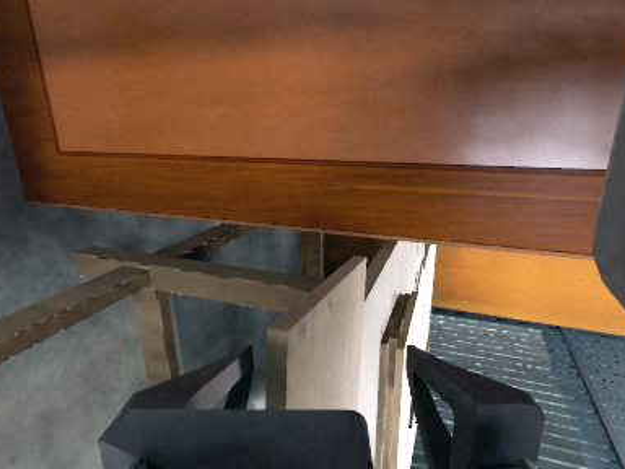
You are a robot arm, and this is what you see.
Check if pixel (612, 119) is closer to camera than the light wooden plank at (381, 430). Answer yes or no. Answer: Yes
Where along the depth axis is pixel (65, 381), counting from the camera? Tell me briefly. Answer: I'd estimate 934 millimeters.
Looking at this photo, is pixel (288, 215) farther from the camera than pixel (33, 466)? Answer yes or no. Answer: No
Roughly how far is pixel (65, 381) from the light wooden plank at (381, 430) in the actual scene? Tell me briefly. Answer: Just about 830 millimeters.
distance from camera to pixel (199, 127)? Tell me briefly. Answer: It's roughly 598 millimeters from the lens.
camera to pixel (48, 82) distance pls
Tell me briefly. Answer: It's 691 millimeters away.
